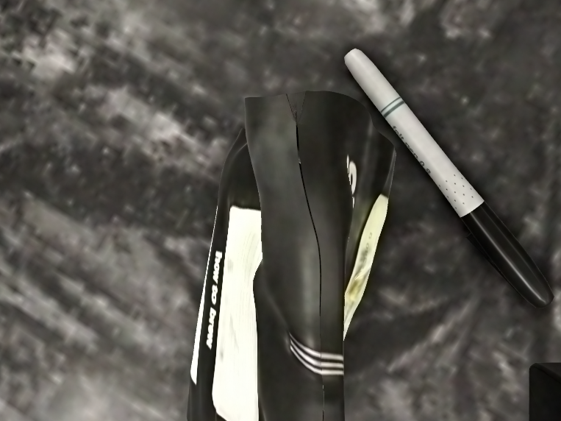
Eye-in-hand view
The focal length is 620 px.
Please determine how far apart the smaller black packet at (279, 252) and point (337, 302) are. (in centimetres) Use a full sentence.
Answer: The smaller black packet at (279, 252) and point (337, 302) are 1.7 cm apart.
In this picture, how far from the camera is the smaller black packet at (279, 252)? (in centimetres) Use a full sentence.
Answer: The smaller black packet at (279, 252) sits 14.4 cm from the camera.
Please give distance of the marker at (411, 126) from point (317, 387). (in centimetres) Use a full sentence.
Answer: In the real scene, the marker at (411, 126) and point (317, 387) are separated by 15.0 cm, point to point.
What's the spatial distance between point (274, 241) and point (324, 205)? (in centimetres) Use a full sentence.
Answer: Measured in 3D, the distance from point (274, 241) to point (324, 205) is 1.6 cm.
